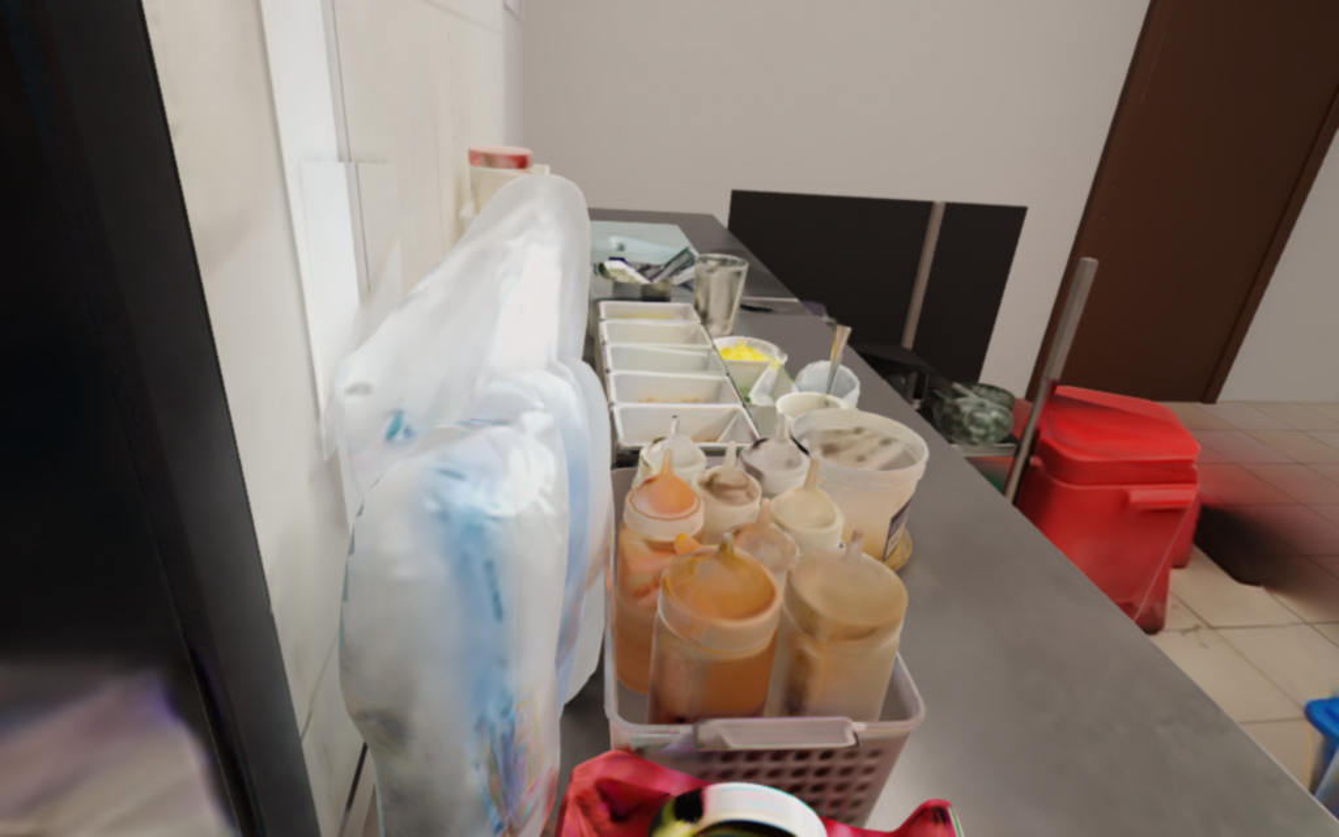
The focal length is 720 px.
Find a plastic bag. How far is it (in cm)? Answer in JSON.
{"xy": [442, 645], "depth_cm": 27.6}
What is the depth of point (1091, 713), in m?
0.53
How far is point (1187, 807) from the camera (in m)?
0.47
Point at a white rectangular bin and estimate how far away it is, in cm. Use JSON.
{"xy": [658, 391], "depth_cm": 83.7}
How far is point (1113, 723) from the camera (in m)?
0.52
